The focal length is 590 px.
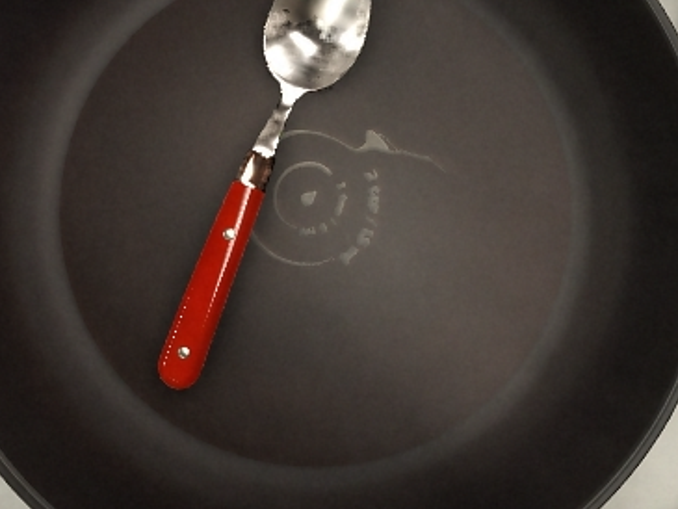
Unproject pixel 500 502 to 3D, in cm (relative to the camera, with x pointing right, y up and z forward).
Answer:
(6.4, -9.8, 21.2)

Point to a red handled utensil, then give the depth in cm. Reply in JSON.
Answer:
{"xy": [316, 26], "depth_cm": 23.5}

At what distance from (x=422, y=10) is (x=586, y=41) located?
74 mm

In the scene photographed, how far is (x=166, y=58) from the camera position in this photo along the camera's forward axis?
23.8 cm

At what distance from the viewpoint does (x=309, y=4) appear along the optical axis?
231 millimetres

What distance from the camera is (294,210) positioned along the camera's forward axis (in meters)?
0.238

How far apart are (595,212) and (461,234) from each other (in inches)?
2.47

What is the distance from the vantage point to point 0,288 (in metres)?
0.215

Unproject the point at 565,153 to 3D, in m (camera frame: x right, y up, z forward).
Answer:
(0.101, 0.045, 0.245)

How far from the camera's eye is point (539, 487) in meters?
0.207

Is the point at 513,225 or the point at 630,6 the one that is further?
the point at 513,225

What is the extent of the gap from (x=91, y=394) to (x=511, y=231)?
0.191 meters

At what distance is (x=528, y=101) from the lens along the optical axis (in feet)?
0.803

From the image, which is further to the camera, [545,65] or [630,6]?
[545,65]

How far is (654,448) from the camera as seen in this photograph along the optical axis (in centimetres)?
24.7

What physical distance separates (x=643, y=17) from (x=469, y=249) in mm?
122

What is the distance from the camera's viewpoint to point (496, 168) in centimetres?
24.3
